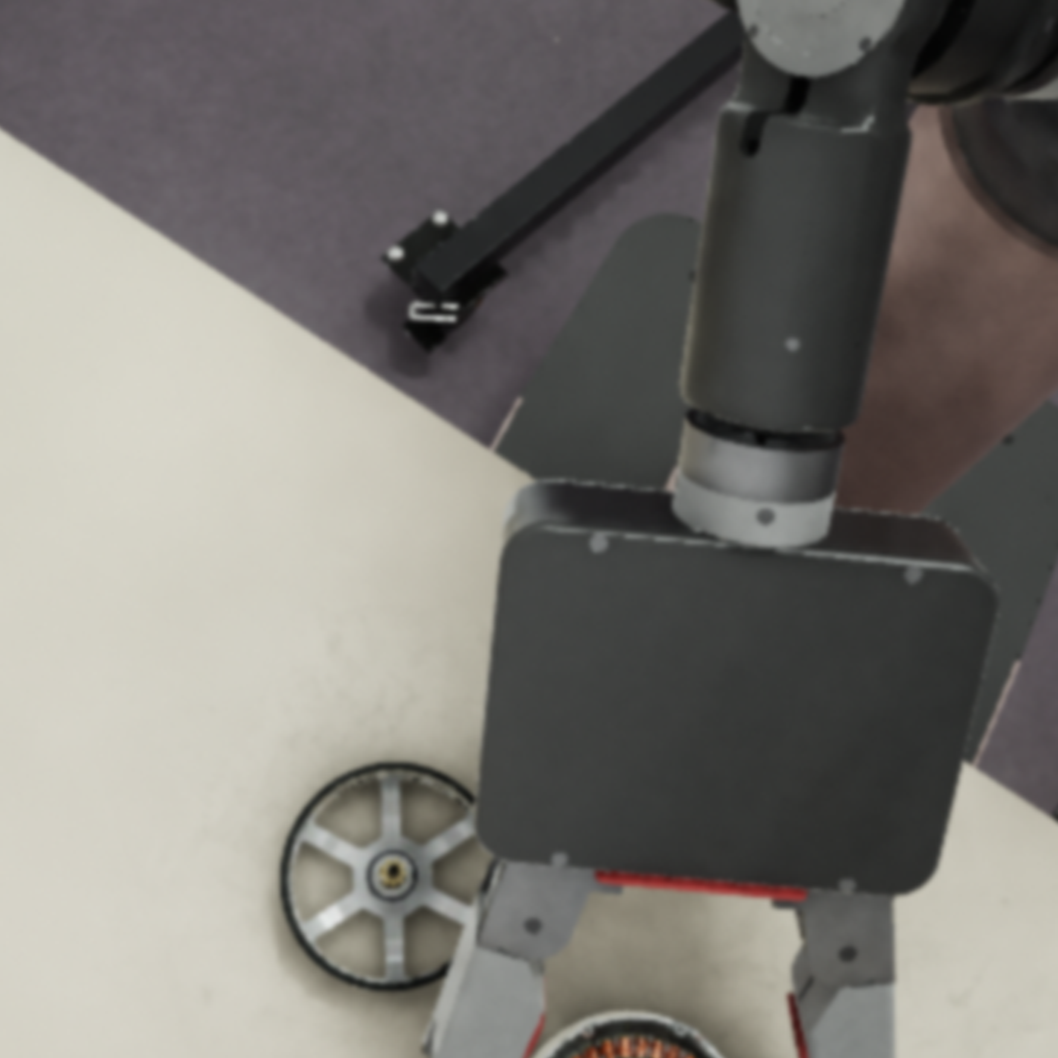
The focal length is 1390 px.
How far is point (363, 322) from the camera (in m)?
1.507
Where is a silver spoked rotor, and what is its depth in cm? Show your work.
Location: (360, 901)
Endpoints: (370, 990), (381, 763)
Size in the image = √((381 − 370)² + (990 − 763)²) = 227 px
True size ≈ 8.4 cm
Distance from the camera = focal length × true size / size in the image = 1390 × 8.4 / 227 = 51.4 cm
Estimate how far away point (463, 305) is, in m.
1.412
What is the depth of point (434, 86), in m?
1.616
